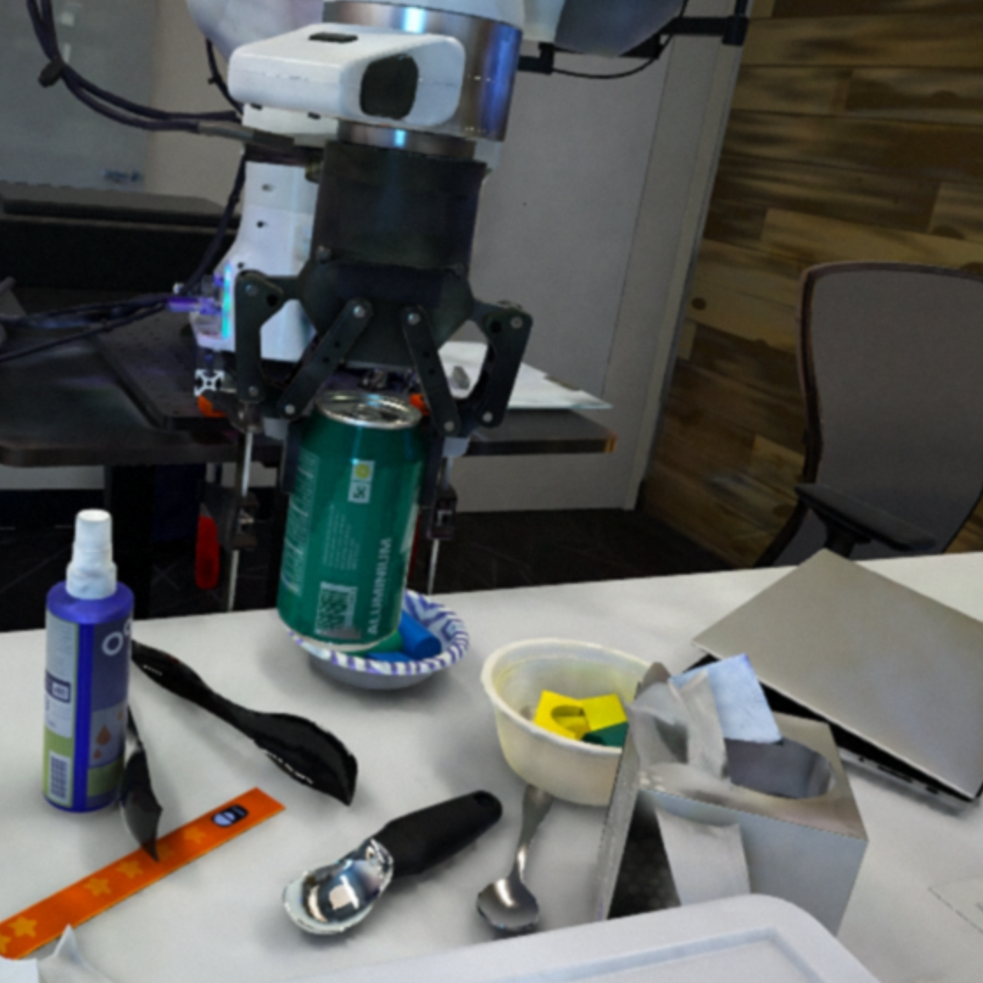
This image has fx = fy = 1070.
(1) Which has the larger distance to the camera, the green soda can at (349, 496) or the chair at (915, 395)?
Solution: chair
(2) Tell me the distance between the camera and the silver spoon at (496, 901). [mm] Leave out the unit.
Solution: 626
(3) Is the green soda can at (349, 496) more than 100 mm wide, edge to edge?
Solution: No.
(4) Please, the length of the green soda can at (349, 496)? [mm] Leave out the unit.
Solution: 131
